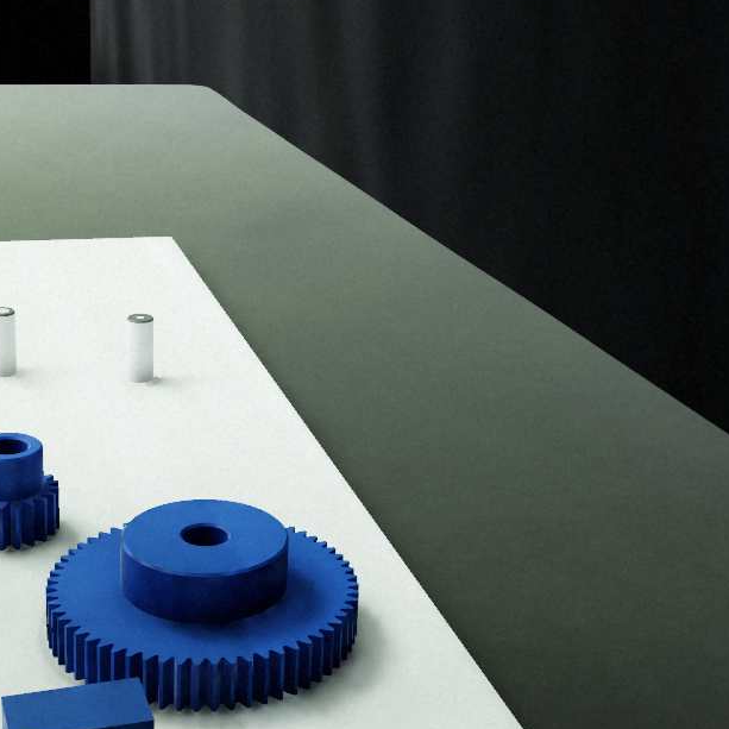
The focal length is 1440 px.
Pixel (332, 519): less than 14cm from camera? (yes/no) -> No.
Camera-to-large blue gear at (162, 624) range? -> 27.4cm.
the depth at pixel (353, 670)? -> 28.1cm.
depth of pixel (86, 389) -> 41.2cm.
